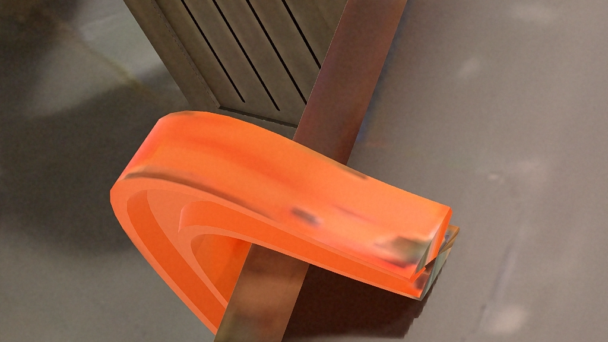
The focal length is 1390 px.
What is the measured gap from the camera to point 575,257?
314 mm

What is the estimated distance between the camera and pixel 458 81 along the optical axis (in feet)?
1.181

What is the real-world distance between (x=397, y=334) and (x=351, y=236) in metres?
0.026

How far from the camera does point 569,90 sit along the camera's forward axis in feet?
1.106

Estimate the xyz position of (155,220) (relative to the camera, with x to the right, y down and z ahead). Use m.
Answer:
(-0.043, 0.014, 0.401)

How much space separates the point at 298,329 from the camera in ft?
1.156

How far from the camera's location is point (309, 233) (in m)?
0.333

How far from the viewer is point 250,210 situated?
1.108 ft

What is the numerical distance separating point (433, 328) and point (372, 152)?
58 mm

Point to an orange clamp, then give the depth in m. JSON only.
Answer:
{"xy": [190, 208], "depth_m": 0.372}

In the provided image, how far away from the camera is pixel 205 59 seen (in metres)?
1.554

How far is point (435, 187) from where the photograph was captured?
0.348 meters

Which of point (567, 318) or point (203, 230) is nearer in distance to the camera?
point (567, 318)

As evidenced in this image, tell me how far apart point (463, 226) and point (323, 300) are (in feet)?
0.137

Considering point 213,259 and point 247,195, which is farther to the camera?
point 213,259

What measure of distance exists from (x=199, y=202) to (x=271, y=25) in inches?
41.02

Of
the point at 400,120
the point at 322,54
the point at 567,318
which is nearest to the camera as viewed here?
the point at 567,318

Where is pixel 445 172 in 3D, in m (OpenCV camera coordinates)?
(0.035, 0.000, 0.348)
